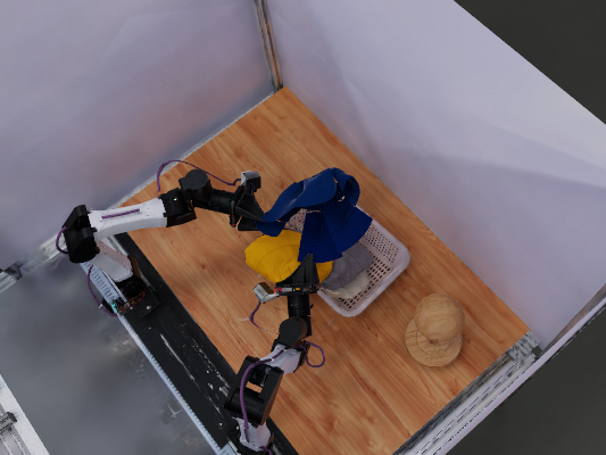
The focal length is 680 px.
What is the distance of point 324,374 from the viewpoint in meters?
1.89

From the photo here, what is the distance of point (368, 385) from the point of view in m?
1.87

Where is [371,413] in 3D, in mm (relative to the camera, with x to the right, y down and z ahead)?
(184, 500, 1839)

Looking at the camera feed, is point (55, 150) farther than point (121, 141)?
No

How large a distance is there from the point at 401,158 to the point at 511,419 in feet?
3.98

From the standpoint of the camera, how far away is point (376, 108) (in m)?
1.80

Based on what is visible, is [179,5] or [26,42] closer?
[26,42]

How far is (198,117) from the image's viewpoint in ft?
7.20

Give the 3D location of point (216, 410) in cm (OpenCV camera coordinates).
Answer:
(-23.7, 50.0, 187.9)

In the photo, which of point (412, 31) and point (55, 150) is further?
point (55, 150)

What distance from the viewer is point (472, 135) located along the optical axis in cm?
146.7

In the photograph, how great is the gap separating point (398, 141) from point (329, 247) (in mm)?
359

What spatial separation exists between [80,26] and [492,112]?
0.97 m

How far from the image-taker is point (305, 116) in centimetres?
223.7

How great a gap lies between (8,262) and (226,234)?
0.67 meters

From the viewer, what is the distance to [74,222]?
1648 mm

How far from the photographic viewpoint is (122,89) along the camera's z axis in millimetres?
1867

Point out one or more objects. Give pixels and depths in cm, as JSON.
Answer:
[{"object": "blue hat", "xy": [332, 228], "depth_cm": 166.8}, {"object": "cream hat", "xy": [362, 281], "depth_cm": 194.1}, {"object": "white plastic basket", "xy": [399, 265], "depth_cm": 192.6}, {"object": "wooden hat stand", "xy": [437, 329], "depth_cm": 168.6}]
